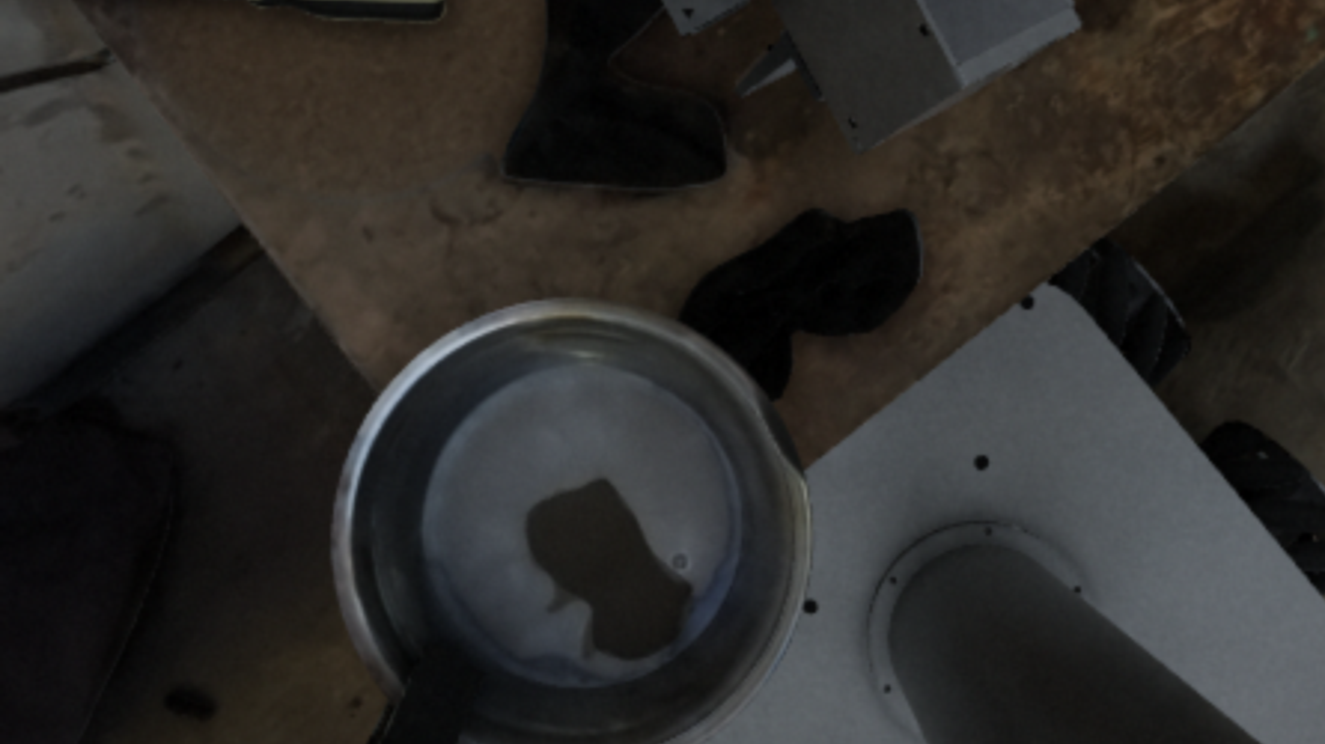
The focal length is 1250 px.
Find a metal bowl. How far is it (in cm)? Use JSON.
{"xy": [558, 498], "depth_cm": 52.9}
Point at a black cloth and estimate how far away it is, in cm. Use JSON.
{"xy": [841, 299], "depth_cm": 57.7}
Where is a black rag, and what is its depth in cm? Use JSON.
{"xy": [579, 114], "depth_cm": 56.8}
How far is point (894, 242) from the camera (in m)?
0.578
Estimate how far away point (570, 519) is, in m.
0.529
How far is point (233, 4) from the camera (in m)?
0.585
